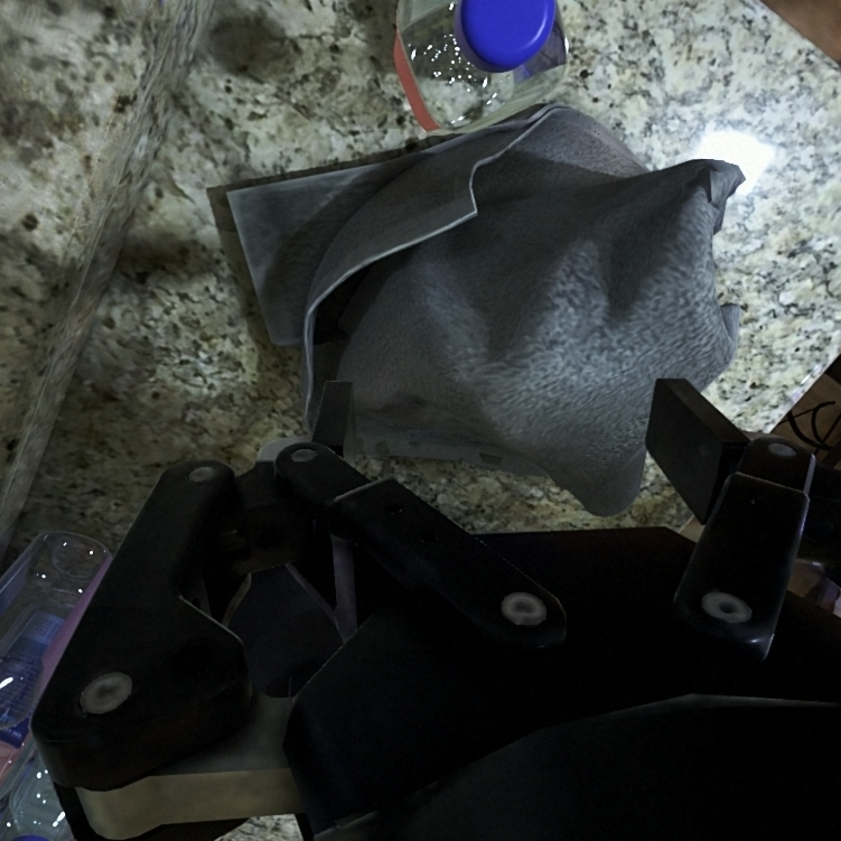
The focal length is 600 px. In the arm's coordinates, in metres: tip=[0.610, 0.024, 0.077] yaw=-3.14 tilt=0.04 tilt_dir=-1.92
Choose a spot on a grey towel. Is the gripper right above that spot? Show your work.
Grey towel: at (428, 307)
Spot straight below the gripper: (456, 302)
Gap right in the image ≈ -0.012 m
Gap up in the image ≈ -0.003 m
Image right, in the arm's axes = (cos(yaw), sin(yaw)) = (cos(-3.14), sin(-3.14)) = (-1.000, -0.002)
Image up, in the arm's axes = (-sin(yaw), cos(yaw)) = (0.002, -1.000)
Move = gap right × image right + gap up × image up = -0.012 × (-1.000, -0.002) + (-0.003) × (0.002, -1.000) = (0.012, 0.003) m
New position = tip + move = (0.610, 0.024) + (0.012, 0.003) = (0.622, 0.027) m
Distance to move = √(0.012² + 0.003²) = 0.012 m
Lined up (within 0.02 m)? 0.012 < 0.02, so yes
